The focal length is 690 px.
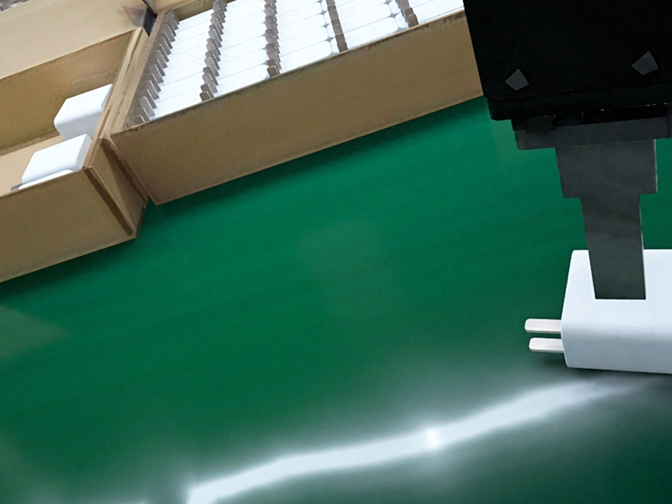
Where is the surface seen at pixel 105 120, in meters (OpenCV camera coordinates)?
(-0.169, -0.097, 0.514)

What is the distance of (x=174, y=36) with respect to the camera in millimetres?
647

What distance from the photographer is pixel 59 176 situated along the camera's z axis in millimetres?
466

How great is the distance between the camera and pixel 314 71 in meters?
0.467

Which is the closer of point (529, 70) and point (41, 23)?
point (529, 70)

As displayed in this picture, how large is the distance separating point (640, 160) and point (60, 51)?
0.622m

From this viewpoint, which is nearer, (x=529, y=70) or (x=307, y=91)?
(x=529, y=70)

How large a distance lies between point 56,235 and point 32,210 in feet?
0.082

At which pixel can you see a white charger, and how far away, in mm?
[638,343], 268 mm

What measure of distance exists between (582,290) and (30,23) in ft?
2.465

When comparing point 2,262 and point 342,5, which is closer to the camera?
point 2,262

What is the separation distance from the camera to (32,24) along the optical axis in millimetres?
807

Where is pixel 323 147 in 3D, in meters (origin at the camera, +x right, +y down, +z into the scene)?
(-0.009, -0.076, 0.505)

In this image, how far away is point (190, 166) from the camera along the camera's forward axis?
50.6cm

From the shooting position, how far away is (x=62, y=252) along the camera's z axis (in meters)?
0.504

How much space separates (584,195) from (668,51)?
6.9 centimetres

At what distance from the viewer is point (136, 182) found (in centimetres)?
52.7

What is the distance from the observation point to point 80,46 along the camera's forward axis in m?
0.667
